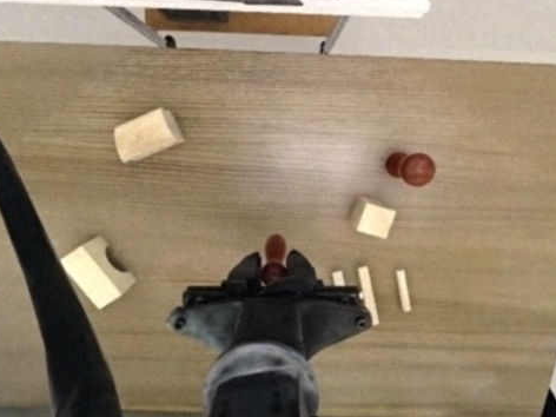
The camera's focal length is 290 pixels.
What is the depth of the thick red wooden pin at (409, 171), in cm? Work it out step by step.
Real size ≈ 2.5 cm
Opposite edges: (409, 184), (411, 154)
Size in pixels = sqrt((411 - 409)^2 + (184 - 154)^2) = 30 px
Distance = focal length * real size / size in pixels = 290 * 2.5 / 30 = 24.2 cm
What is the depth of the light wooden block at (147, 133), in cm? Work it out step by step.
Real size ≈ 5.5 cm
Opposite edges: (116, 147), (176, 122)
Size in pixels = sqrt((176 - 116)^2 + (147 - 122)^2) = 65 px
Distance = focal length * real size / size in pixels = 290 * 5.5 / 65 = 24.5 cm
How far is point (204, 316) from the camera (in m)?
0.146
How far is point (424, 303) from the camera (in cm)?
32.1
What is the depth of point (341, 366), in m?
0.336
